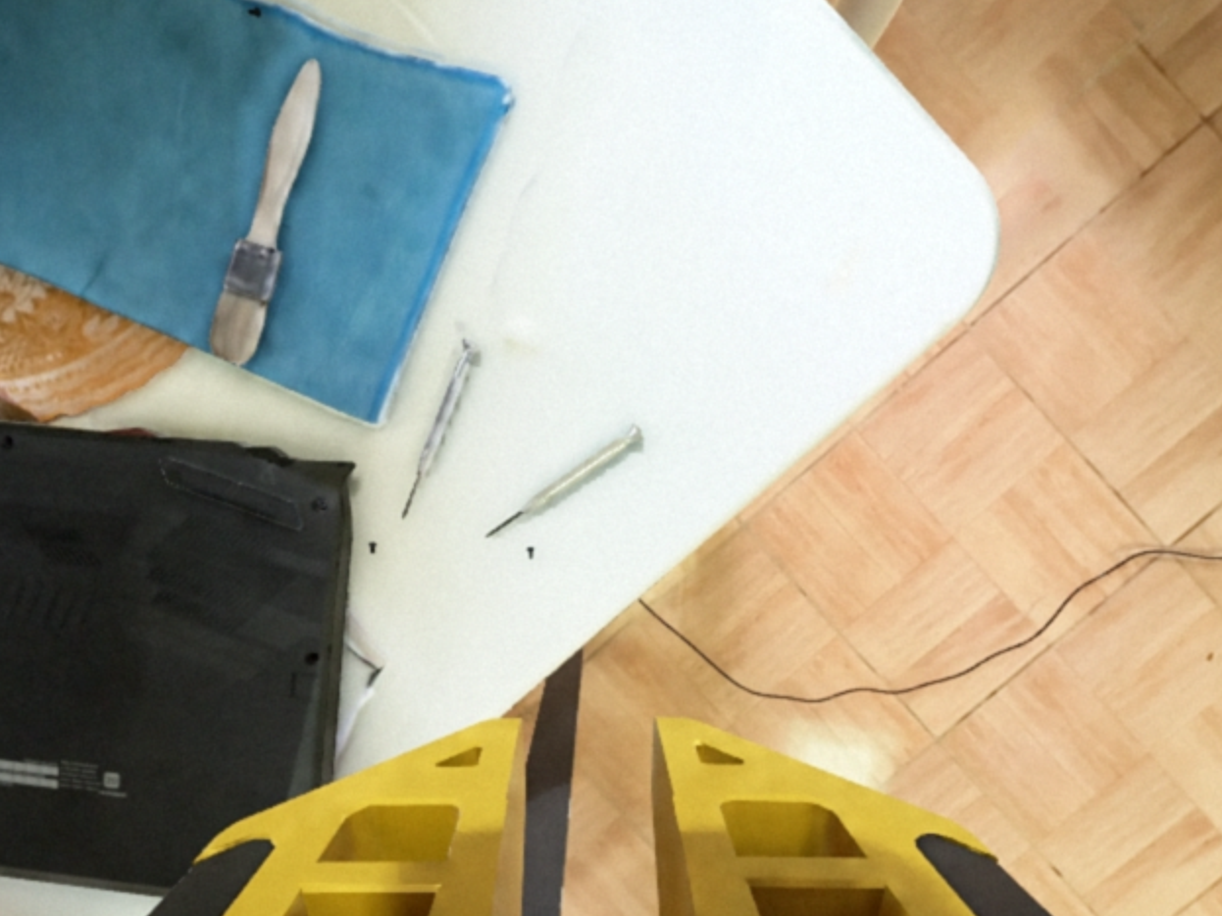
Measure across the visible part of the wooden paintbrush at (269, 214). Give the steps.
True size ~ 16.3 cm
Endpoints: (226, 360), (316, 61)
Size in the image = sqrt((316 - 226)**2 + (360 - 61)**2) = 312 px
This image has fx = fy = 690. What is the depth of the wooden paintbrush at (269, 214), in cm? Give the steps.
Depth = focal length * true size / size in the image = 690 * 16.3 / 312 = 36.0 cm
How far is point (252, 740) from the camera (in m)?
0.36
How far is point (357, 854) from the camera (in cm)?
6.6
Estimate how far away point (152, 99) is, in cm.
36.9
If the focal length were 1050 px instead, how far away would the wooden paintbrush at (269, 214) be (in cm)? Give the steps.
Depth = focal length * true size / size in the image = 1050 * 16.3 / 312 = 54.9 cm
